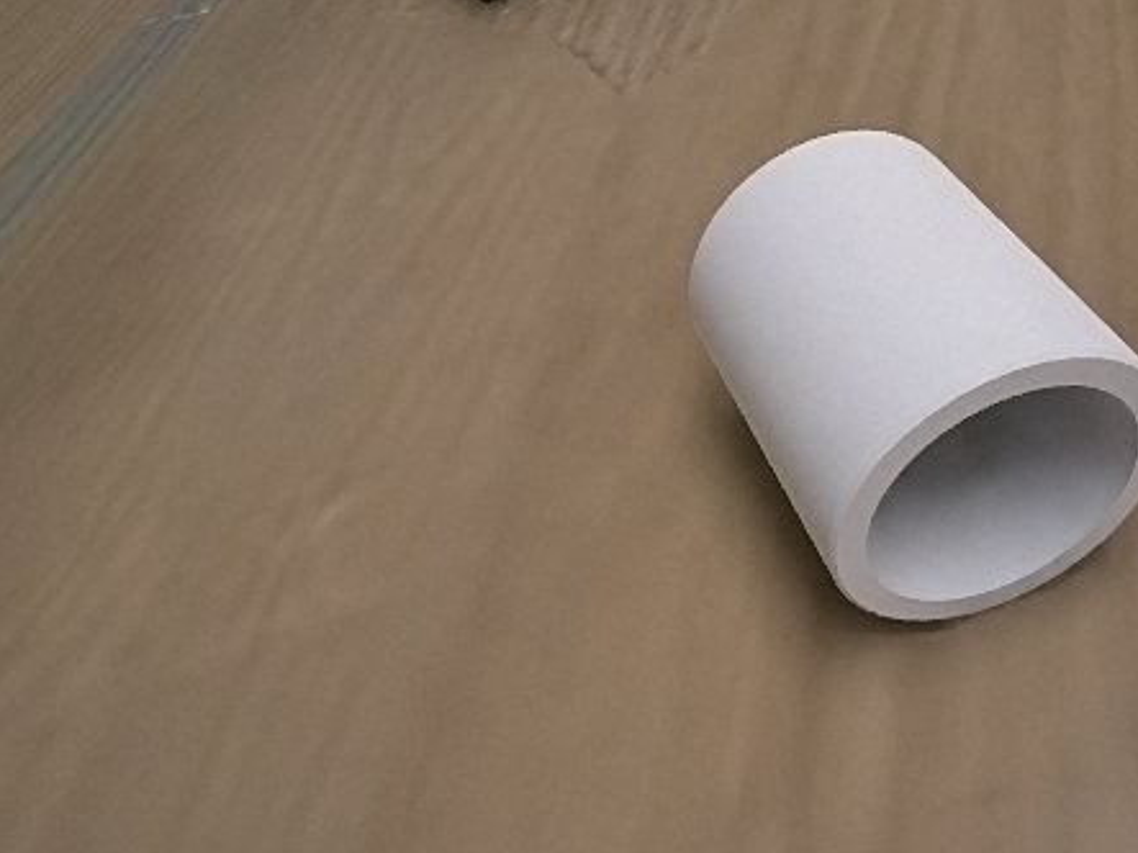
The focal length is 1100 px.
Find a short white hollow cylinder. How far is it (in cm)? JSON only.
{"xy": [892, 335], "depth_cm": 9.5}
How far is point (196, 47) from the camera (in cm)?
27.4
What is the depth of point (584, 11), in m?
0.230
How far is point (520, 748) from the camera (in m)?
0.116
